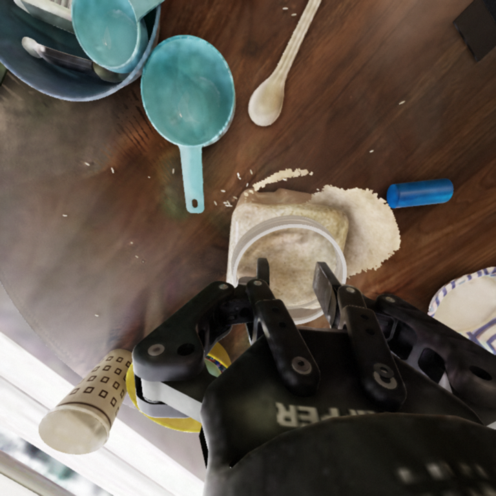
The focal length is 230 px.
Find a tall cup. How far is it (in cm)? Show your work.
Pixel: (93, 404)
Edge pixels: (76, 385), (112, 423)
Size in the image = √((112 − 76)² + (423 − 385)²) = 52 px
Actual size ≈ 7.5 cm
Depth = focal length × actual size ÷ size in the image = 230 × 7.5 ÷ 52 = 33.2 cm
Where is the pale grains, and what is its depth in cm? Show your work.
Pixel: (373, 228)
Edge pixels: (334, 186), (381, 264)
Size in the image = √((381 − 334)² + (264 − 186)²) = 91 px
Actual size ≈ 7.3 cm
Depth = focal length × actual size ÷ size in the image = 230 × 7.3 ÷ 91 = 18.5 cm
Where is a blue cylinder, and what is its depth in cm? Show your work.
Pixel: (406, 199)
Edge pixels: (418, 180), (421, 205)
Size in the image = √((421 − 418)² + (205 − 180)²) = 25 px
Actual size ≈ 2.9 cm
Depth = focal length × actual size ÷ size in the image = 230 × 2.9 ÷ 25 = 26.7 cm
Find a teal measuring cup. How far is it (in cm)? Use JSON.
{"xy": [190, 106], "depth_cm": 27.0}
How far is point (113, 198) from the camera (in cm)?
31.4
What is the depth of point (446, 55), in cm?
24.6
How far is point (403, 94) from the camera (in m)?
0.259
